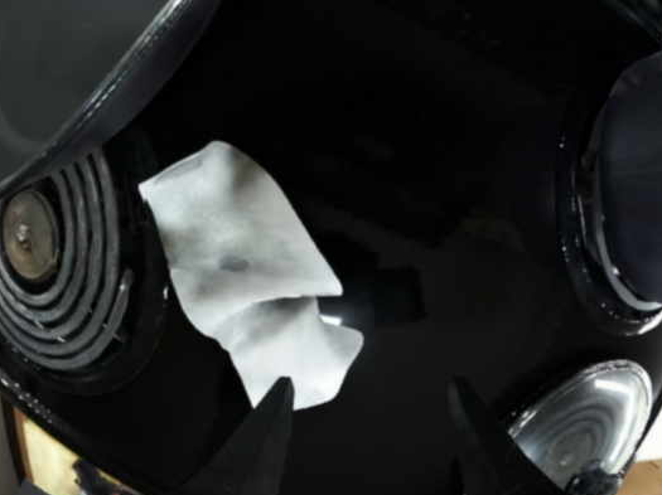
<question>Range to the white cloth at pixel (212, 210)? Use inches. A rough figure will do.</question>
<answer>Around 7 inches.</answer>
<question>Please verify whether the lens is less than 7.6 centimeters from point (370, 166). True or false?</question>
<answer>false</answer>
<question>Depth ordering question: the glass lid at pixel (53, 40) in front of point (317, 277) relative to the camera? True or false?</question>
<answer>true</answer>
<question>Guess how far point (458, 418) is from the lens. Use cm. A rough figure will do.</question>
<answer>Somewhere near 10 centimeters.</answer>
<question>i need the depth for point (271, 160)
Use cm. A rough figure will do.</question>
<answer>Roughly 18 centimeters from the viewpoint.</answer>
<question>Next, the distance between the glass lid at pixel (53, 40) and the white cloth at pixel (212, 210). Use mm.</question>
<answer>My estimate is 112 millimeters.</answer>
